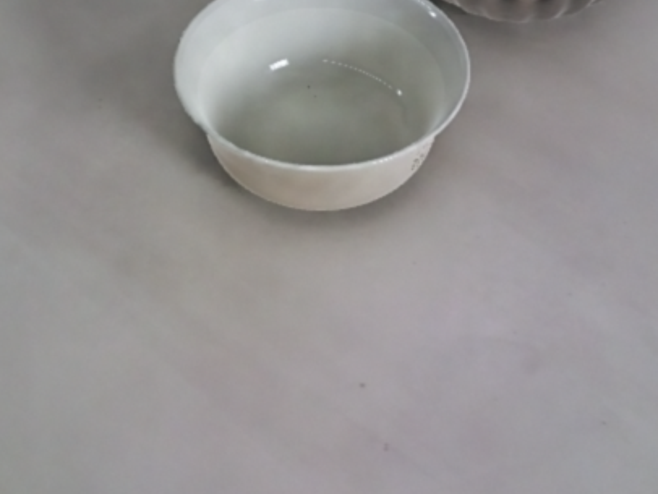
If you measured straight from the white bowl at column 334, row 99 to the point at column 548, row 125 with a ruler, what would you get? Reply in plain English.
Estimated: 9.9 cm.
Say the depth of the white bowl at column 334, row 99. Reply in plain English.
Somewhere near 72.5 cm.
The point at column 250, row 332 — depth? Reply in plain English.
I'd say 64.3 cm.
